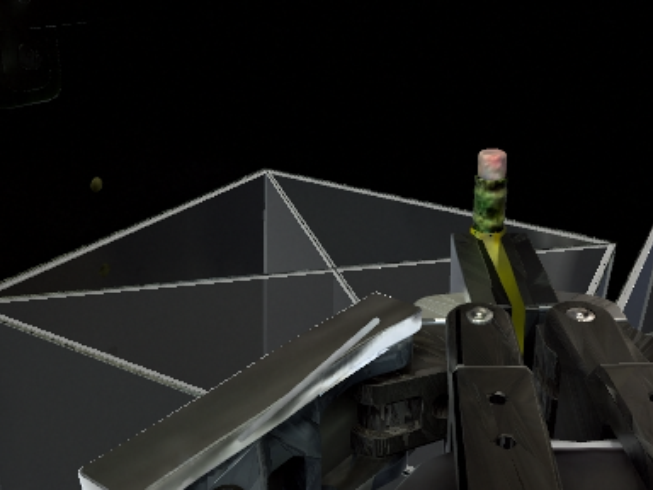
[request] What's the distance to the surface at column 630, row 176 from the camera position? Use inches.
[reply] 24.3 in from the camera.
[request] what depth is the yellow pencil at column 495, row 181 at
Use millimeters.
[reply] Looks like 155 mm.
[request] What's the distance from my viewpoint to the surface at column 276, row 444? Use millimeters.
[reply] Maybe 100 mm.
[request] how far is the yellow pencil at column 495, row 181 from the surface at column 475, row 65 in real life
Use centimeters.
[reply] I get 41.3 cm.
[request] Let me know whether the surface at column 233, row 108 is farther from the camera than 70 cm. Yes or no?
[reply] no
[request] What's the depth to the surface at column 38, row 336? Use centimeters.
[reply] Maybe 18.1 cm.
